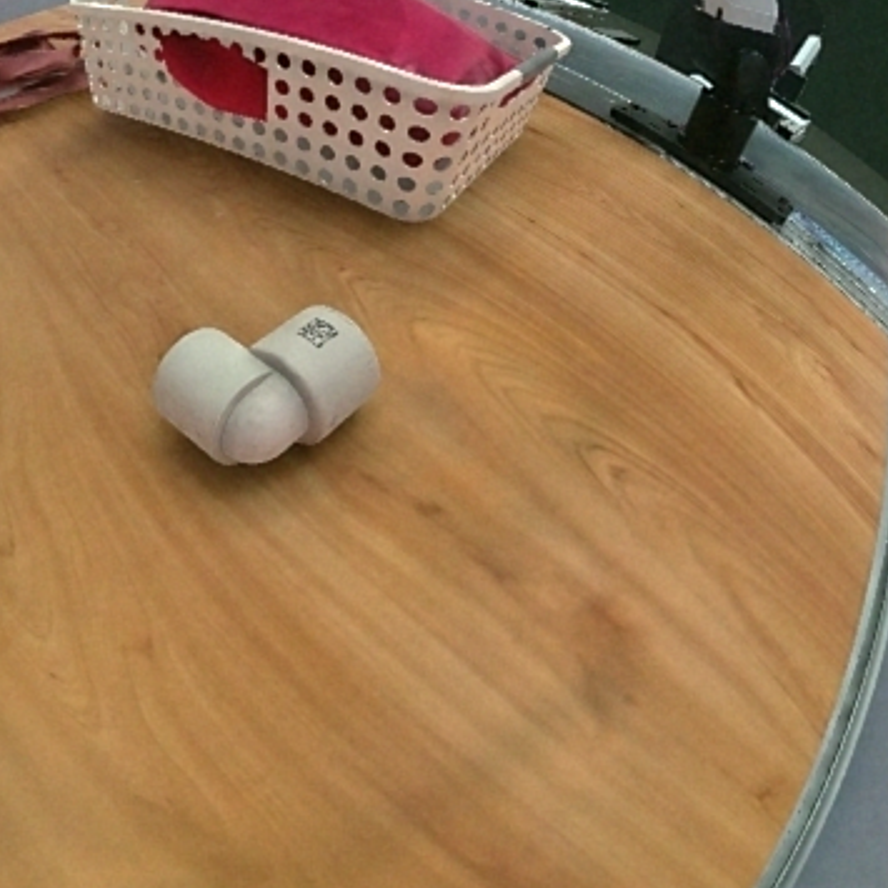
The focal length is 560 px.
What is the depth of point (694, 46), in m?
0.351
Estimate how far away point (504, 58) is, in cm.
27.4
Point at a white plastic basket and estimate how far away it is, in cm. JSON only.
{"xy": [228, 133], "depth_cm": 27.8}
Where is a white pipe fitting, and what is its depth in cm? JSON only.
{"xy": [253, 406], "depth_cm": 15.8}
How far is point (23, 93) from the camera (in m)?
0.329
